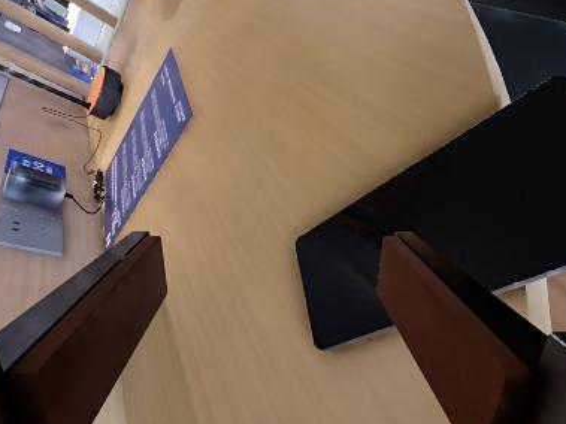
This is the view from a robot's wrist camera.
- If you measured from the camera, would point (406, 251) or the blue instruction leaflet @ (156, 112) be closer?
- Point (406, 251).
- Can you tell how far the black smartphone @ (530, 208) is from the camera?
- 14.8 centimeters.
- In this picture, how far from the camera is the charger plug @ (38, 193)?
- 55.1 centimeters.
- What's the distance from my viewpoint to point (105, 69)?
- 74.1 centimeters.
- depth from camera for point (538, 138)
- 15.6 centimeters.
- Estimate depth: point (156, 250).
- 7.6 centimeters.
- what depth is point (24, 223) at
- 51.8 centimeters.
